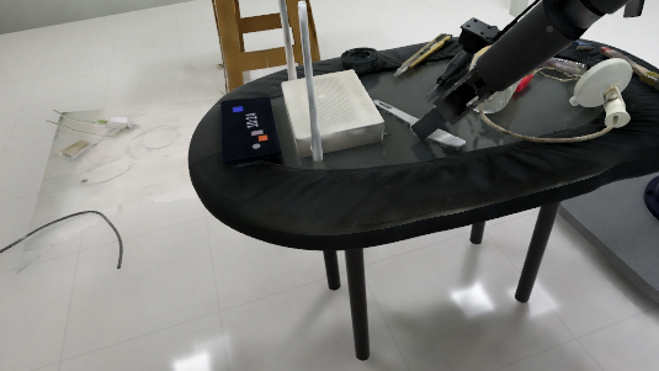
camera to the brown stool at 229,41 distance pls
57.4 inches
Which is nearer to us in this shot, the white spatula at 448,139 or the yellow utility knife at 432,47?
the white spatula
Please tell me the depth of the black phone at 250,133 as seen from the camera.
21.6 inches
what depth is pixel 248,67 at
59.4 inches
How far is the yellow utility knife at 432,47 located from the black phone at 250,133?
13.4 inches
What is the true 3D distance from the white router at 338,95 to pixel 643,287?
25.8 inches
